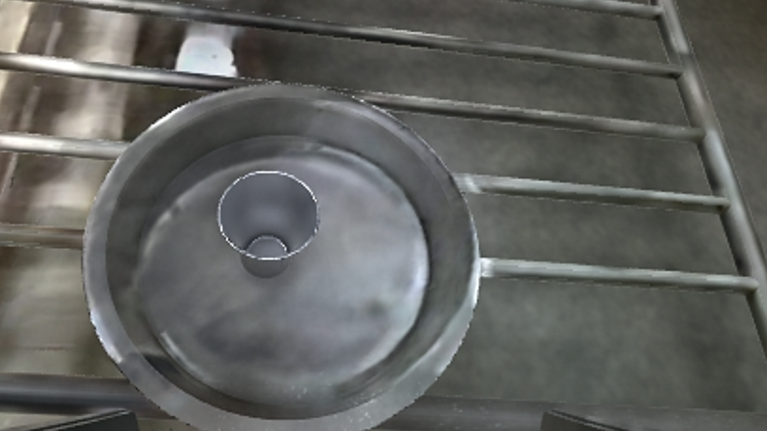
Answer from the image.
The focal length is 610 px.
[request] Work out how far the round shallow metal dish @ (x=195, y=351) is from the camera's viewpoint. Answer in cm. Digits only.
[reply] 40.3
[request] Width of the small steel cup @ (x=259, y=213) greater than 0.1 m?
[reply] No.
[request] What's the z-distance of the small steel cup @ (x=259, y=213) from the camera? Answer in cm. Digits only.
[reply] 42.5
